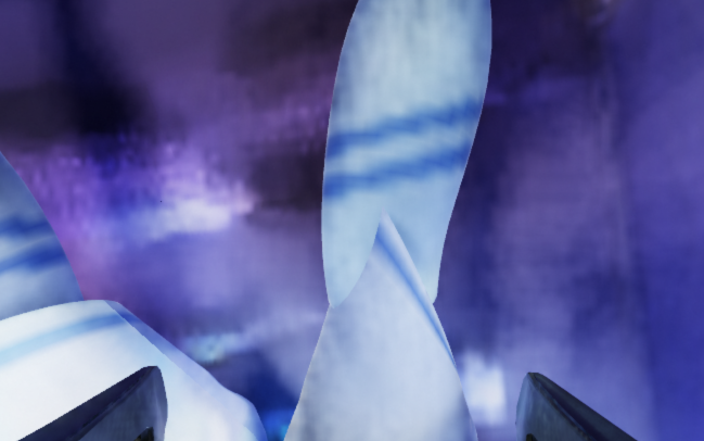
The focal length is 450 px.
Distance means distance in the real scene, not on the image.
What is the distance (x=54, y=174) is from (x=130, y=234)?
0.044m

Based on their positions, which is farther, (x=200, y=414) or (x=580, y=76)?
(x=580, y=76)

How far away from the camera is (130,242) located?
0.634 feet

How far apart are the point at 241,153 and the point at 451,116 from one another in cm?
10.8

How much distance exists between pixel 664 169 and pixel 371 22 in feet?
0.350

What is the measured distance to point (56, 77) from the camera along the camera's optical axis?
203 millimetres

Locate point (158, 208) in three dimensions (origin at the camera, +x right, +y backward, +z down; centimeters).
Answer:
(-8.1, -19.3, -0.5)

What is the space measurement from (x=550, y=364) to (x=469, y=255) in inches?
1.98

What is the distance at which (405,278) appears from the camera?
99 millimetres

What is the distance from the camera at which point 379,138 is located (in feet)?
0.347

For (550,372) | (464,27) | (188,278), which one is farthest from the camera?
(188,278)

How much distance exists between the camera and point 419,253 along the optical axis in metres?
0.109

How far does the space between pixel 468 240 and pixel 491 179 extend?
2.6 cm

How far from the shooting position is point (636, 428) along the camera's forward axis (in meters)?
0.162

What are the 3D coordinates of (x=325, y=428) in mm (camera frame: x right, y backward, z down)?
(-6, -108, 50)

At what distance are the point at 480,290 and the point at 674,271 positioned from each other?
0.063 metres

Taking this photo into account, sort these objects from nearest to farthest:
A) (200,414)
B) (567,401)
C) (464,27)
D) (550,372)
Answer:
(567,401) → (464,27) → (200,414) → (550,372)

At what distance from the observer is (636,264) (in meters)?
0.161

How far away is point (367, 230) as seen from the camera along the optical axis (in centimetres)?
10.7

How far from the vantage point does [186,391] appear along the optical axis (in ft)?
0.453

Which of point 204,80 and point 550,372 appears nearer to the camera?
point 550,372

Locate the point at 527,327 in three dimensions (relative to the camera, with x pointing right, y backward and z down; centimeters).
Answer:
(6.7, -17.0, 4.1)
